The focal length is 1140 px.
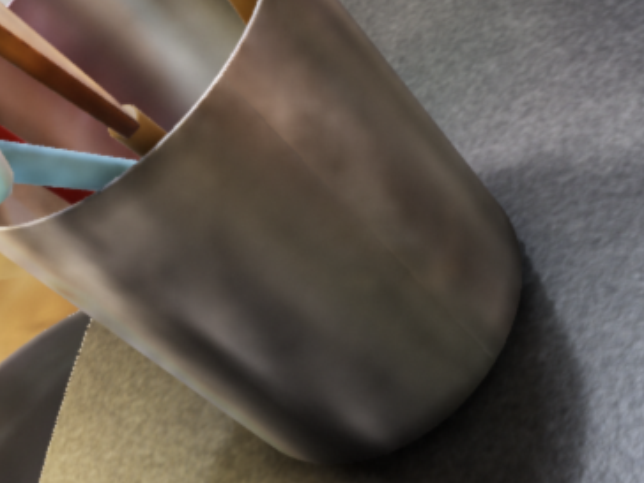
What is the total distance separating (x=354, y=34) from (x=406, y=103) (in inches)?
1.16

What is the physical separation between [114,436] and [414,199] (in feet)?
0.629

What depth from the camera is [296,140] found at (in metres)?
0.296

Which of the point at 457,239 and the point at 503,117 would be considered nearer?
the point at 457,239

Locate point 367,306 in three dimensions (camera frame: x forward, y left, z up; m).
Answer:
(0.332, -0.013, -0.019)

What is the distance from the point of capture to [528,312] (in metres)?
0.381

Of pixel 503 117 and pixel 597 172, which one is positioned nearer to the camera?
pixel 597 172

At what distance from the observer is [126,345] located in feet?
1.604

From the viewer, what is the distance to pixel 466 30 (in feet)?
1.567

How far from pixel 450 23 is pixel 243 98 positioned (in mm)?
224

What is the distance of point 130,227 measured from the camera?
0.287m

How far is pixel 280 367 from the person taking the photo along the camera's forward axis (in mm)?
337

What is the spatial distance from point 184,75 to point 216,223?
12.5cm

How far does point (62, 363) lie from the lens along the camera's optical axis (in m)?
0.979

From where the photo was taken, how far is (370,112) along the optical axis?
1.049 ft

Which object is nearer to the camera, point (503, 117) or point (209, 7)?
point (209, 7)

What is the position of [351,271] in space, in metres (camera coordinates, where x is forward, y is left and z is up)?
(0.323, -0.008, -0.008)
